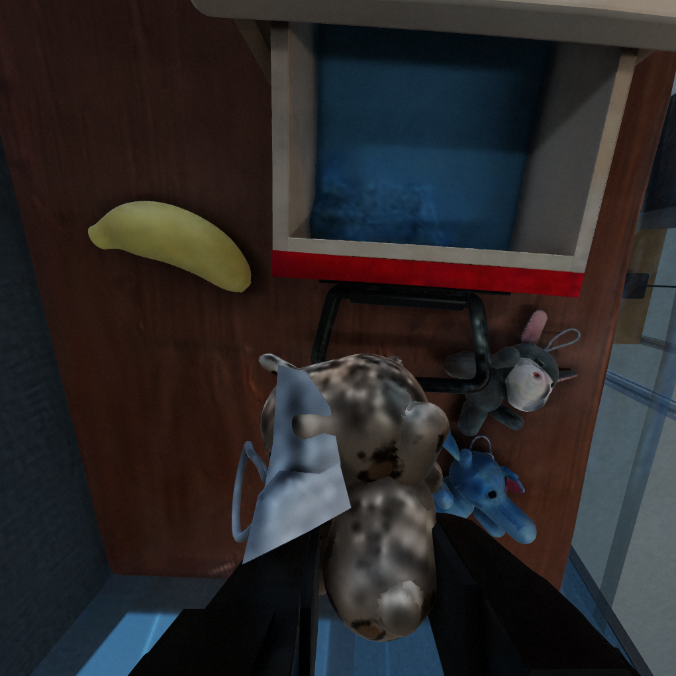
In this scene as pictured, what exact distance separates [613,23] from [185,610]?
157mm

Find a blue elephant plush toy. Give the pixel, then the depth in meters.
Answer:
[496, 513], 0.177 meters

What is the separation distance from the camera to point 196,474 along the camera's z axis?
24.5 cm

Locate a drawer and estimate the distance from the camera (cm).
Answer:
[574,179], 9.8 cm

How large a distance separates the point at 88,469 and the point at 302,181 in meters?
0.28

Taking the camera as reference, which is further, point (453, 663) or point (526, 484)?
point (526, 484)

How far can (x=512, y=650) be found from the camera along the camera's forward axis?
3.5 centimetres

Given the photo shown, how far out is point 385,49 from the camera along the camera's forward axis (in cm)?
12.5

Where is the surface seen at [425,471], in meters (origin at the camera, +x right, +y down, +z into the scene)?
(0.021, 0.031, 0.066)

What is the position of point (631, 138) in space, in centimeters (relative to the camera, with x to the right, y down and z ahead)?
(17.2, -11.6, 15.3)

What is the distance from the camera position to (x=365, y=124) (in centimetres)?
13.6

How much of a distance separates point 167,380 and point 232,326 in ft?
0.21

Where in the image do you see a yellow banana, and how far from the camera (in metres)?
(177, 241), 0.168 metres

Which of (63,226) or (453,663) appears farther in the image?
(63,226)

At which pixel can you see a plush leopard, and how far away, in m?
[350, 437], 0.065 m

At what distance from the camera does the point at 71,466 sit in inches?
9.85

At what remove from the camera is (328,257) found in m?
0.11

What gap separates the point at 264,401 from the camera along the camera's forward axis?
0.22 meters

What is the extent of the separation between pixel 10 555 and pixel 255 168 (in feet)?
0.96

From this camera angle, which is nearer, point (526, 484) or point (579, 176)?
point (579, 176)

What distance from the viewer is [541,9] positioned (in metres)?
0.07
